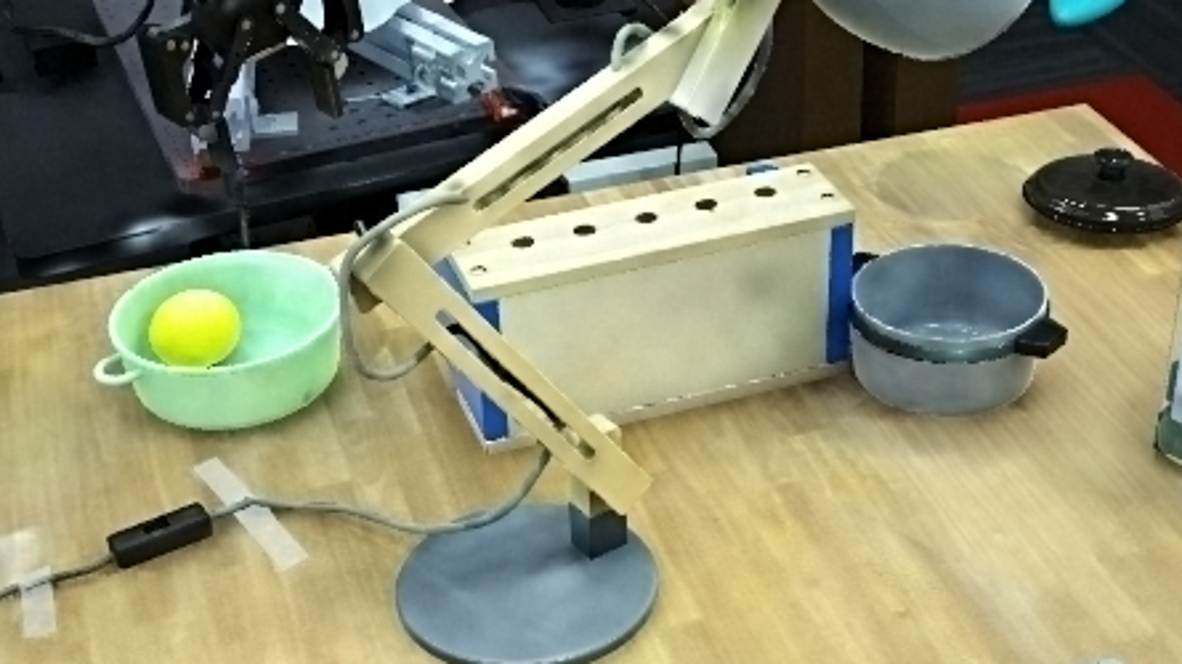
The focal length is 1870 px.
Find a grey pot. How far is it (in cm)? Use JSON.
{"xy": [976, 298], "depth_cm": 124.7}
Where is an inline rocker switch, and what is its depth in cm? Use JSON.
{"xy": [163, 537], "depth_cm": 110.5}
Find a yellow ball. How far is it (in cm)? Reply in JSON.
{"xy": [176, 322], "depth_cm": 124.1}
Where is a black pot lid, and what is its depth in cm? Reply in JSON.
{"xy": [1108, 187], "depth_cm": 135.8}
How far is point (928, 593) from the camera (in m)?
1.04
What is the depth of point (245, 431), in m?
1.22
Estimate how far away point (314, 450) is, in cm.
119.4
